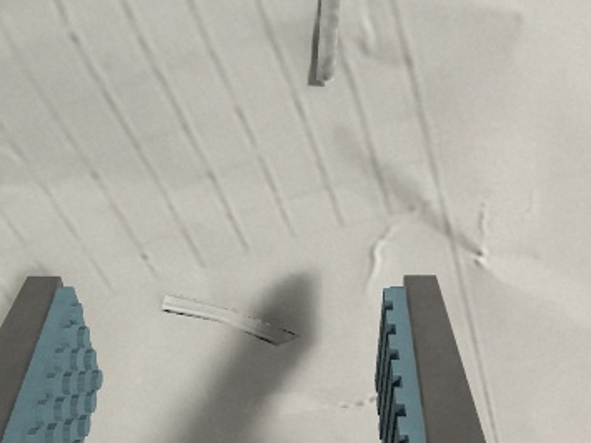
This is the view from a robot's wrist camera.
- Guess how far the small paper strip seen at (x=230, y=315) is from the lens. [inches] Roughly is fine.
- 6 in from the camera.
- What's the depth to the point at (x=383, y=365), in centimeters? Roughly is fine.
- Close to 10 cm.
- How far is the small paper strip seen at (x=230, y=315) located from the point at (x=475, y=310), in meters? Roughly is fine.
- 0.05 m
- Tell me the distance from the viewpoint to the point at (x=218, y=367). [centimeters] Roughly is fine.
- Somewhere near 17 cm.
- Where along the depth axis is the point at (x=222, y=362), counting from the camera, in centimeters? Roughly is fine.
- I'd say 17 cm.
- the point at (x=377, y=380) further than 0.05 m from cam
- Yes.
